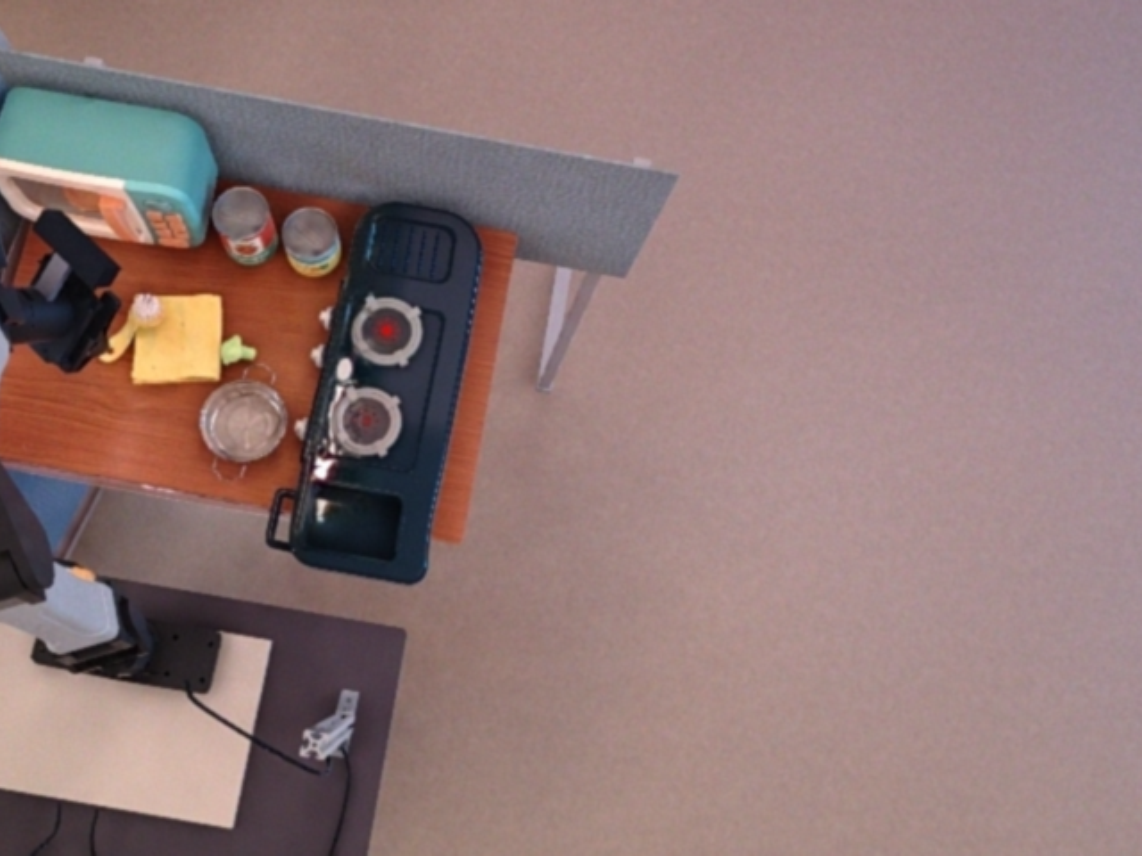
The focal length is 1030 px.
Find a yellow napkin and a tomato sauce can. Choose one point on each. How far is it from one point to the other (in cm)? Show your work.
Yellow napkin: pixel (190, 348), depth: about 123.3 cm
Tomato sauce can: pixel (243, 254), depth: about 123.6 cm
Offset in the image plane: about 13.0 cm
Depth offset = 123.6 - 123.3 = 0.3 cm
Distance = sqrt(offset in the image plane^2 + depth offset^2) = sqrt(13.0^2 + 0.3^2) = 13.0 cm
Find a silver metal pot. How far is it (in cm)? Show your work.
Location: (248, 405)
Edges: (203, 439), (286, 413)
Size in pixels = sqrt((286 - 203)^2 + (439 - 413)^2) = 87 px
Real size: about 9.9 cm
Depth = focal length * real size / size in pixels = 1030 * 9.9 / 87 = 117.2 cm
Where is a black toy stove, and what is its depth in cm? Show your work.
Location: (354, 485)
Edges: (342, 574), (410, 203)
Size in pixels = sqrt((410 - 342)^2 + (574 - 203)^2) = 377 px
Real size: about 45.0 cm
Depth = focal length * real size / size in pixels = 1030 * 45.0 / 377 = 122.9 cm
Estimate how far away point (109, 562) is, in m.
1.889
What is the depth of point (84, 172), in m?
1.127
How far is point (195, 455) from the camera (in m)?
1.215
